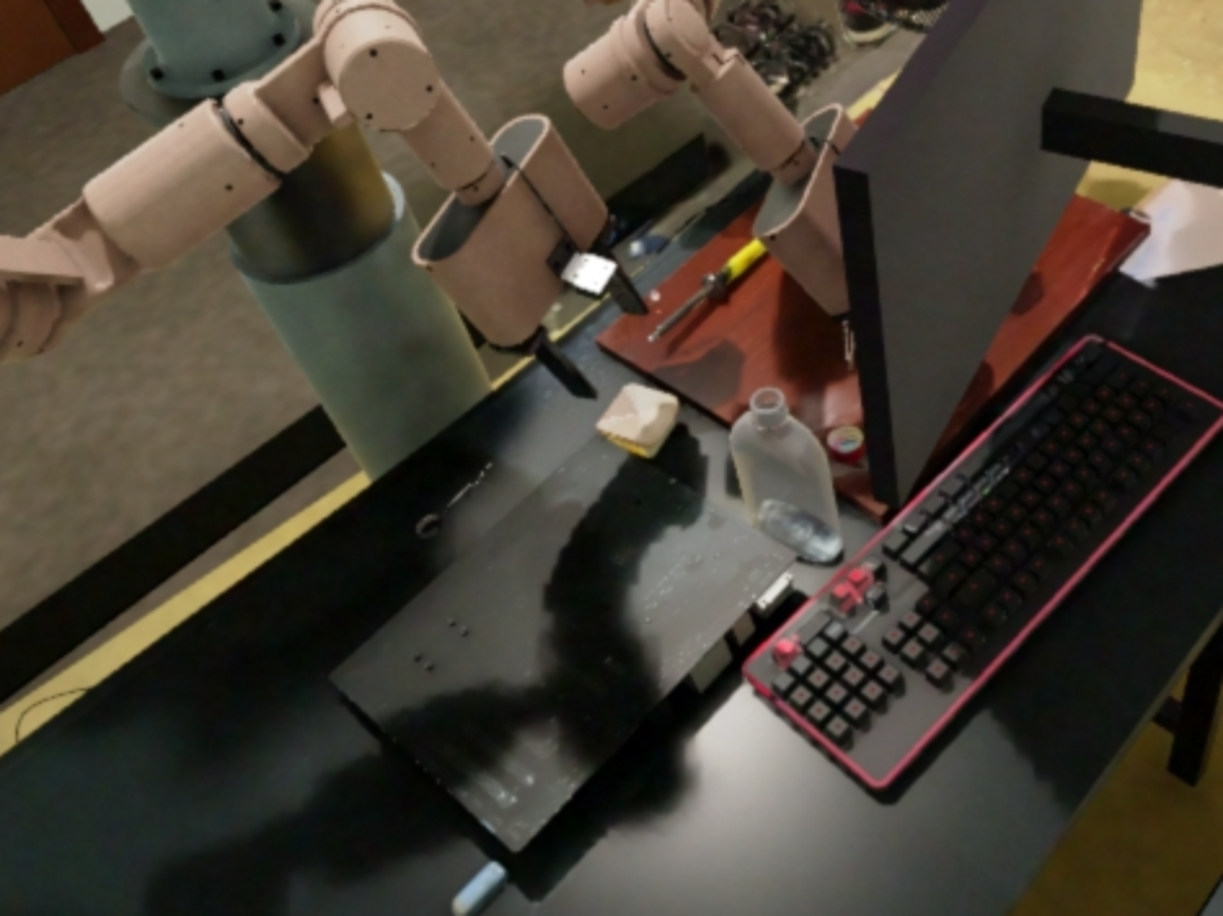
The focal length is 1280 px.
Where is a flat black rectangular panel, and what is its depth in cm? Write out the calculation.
Position in the image: (552, 622)
Opposite edges: (424, 767), (714, 504)
Span in pixels = sqrt((714 - 424)^2 + (767 - 504)^2) = 391 px
Actual span: about 29.6 cm
Distance from the camera = focal length * actual span / span in pixels = 1280 * 29.6 / 391 = 96.9 cm
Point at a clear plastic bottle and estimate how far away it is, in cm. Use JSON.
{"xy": [764, 436], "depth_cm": 94.6}
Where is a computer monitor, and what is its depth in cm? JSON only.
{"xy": [1014, 91], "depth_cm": 90.0}
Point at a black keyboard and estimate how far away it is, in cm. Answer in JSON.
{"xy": [857, 679], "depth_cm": 94.2}
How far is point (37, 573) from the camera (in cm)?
207.2
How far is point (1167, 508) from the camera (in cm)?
103.7
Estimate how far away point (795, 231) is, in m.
0.965
